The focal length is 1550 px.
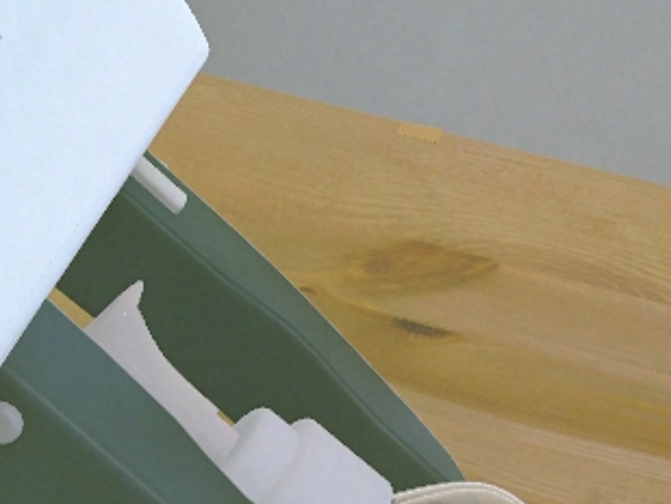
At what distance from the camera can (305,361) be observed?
0.902 feet

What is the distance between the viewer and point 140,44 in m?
0.29

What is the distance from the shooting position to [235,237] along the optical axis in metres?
0.28

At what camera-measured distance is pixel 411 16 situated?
102.3 centimetres

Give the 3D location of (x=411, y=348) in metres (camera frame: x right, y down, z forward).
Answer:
(0.030, 0.038, 0.604)

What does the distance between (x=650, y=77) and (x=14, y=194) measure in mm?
814

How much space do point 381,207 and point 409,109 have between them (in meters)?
0.41

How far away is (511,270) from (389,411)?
0.37 metres

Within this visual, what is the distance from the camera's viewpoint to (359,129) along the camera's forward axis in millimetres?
715

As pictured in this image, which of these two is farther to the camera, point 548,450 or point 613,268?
point 613,268

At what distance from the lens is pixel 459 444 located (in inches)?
22.32

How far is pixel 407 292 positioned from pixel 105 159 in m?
0.39

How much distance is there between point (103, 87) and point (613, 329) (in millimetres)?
387

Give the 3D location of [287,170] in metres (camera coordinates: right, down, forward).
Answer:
(-0.021, -0.036, 0.688)

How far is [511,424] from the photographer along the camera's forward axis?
0.58 m

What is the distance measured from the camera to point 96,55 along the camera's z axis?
276 millimetres

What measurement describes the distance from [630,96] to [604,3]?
0.228 ft

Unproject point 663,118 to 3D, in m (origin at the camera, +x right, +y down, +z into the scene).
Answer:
(0.215, -0.088, 1.007)

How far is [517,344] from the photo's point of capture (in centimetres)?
61.0
